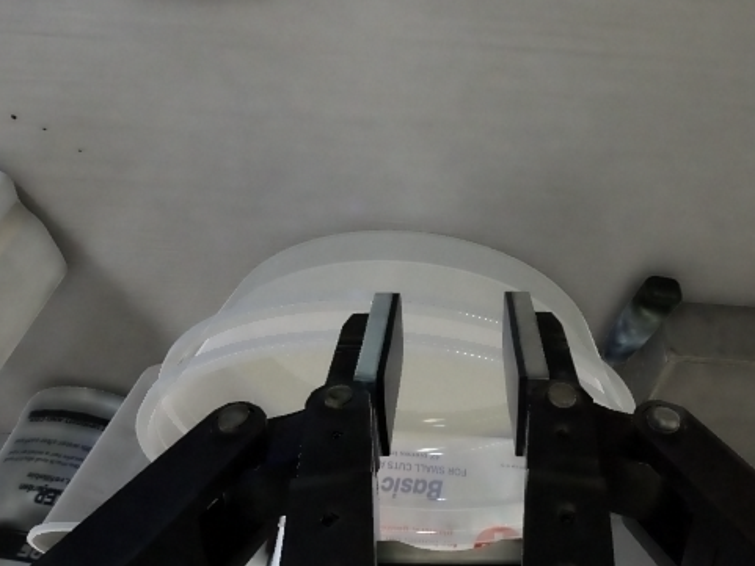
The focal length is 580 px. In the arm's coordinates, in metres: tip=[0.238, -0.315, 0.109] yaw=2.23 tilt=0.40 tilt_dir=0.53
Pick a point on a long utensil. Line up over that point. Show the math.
Long utensil: at (645, 308)
Where the gripper would land: (472, 92)
Offset right in the picture: about 0.095 m
Offset up in the picture: about -0.123 m
Picture right, in the arm's axes = (cos(yaw), sin(yaw)) = (cos(2.23), sin(2.23)) = (-0.612, 0.790)
Picture up, in the arm's axes = (-sin(yaw), cos(yaw)) = (-0.790, -0.612)
Move = offset right * picture right + offset up * picture up = 0.095 * (-0.612, 0.790) + (-0.123) * (-0.790, -0.612) = (0.039, 0.150) m
Target = tip + move = (0.238, -0.315) + (0.039, 0.150) = (0.277, -0.165) m
Distance to move = sqrt(0.039^2 + 0.150^2) = 0.155 m
Lined up to begin with (within 0.02 m)? 0.155 >= 0.02, so no
